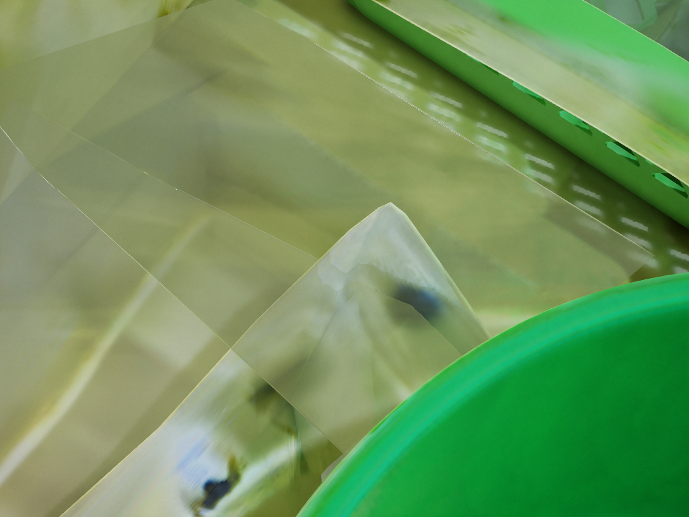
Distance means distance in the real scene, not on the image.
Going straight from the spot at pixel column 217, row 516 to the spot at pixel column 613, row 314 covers 15 cm.
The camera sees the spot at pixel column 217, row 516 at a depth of 57 cm.
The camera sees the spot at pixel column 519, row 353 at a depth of 49 cm.
